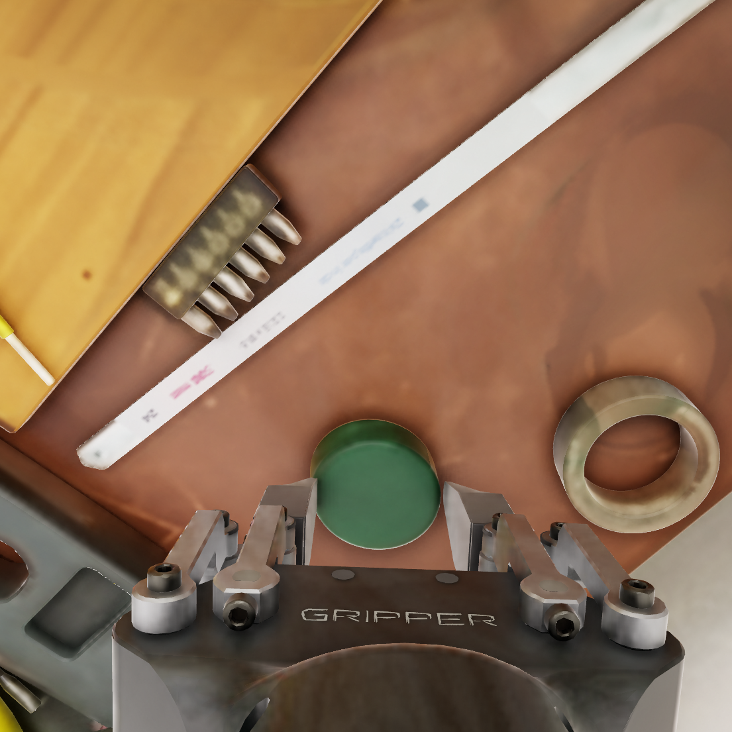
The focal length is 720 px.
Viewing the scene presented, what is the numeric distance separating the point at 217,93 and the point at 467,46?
68 millimetres

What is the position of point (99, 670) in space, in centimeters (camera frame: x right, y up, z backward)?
(-9.1, -10.4, -24.5)

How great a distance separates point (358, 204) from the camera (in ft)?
0.687

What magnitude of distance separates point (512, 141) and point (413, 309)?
57 millimetres

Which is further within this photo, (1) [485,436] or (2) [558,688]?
(1) [485,436]

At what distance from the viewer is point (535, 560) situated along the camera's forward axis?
0.131m

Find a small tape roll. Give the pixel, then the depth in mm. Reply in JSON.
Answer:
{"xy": [651, 499], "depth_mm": 235}

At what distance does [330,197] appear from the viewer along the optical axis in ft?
0.685

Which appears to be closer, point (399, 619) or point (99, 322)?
point (399, 619)

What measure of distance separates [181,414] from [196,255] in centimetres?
5.7

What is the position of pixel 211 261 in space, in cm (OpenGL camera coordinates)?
(-4.4, 3.0, -20.7)

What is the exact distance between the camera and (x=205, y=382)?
228 millimetres

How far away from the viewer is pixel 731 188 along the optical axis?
0.676ft

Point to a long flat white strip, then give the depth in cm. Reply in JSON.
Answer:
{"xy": [256, 321], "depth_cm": 22.1}

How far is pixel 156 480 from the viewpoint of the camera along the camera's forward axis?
0.244 m

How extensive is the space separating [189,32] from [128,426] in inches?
4.76

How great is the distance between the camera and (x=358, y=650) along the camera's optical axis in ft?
0.294

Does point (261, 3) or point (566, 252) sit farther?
point (566, 252)

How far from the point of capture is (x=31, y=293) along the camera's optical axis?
210mm
